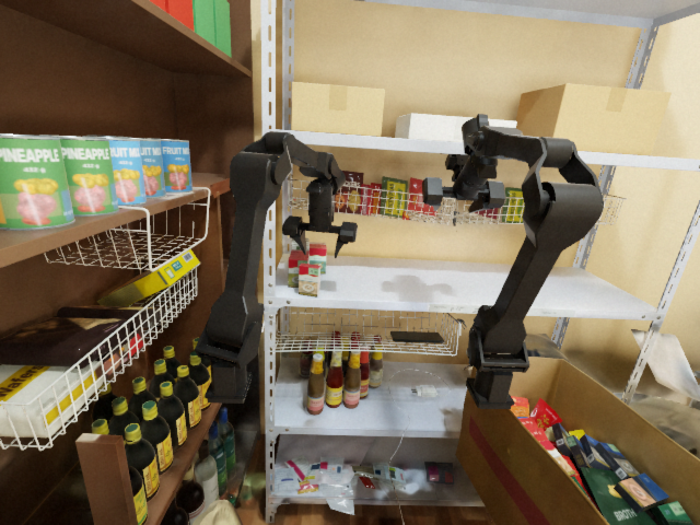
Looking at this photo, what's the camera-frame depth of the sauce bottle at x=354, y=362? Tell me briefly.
Looks like 118.6 cm.

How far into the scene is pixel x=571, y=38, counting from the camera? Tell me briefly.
It's 116.7 cm away.

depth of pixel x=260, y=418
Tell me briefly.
About 162.5 cm.

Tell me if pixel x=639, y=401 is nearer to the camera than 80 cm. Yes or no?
No

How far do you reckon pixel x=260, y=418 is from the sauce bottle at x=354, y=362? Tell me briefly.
Looks like 71.8 cm.

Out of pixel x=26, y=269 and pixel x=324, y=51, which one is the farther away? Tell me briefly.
Pixel x=324, y=51 is further.

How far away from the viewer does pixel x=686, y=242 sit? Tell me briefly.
It's 98.0 cm away.

